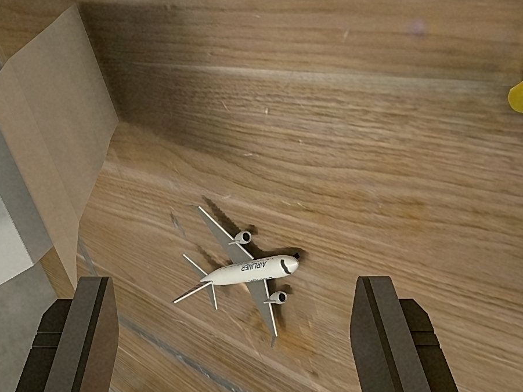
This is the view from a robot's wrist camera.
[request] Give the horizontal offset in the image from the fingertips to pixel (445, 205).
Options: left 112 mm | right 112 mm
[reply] right 112 mm
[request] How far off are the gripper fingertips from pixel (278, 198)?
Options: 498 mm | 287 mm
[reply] 287 mm
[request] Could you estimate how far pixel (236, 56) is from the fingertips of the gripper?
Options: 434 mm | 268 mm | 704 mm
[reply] 268 mm
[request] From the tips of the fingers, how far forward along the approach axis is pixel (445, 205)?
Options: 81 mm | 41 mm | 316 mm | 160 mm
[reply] 160 mm
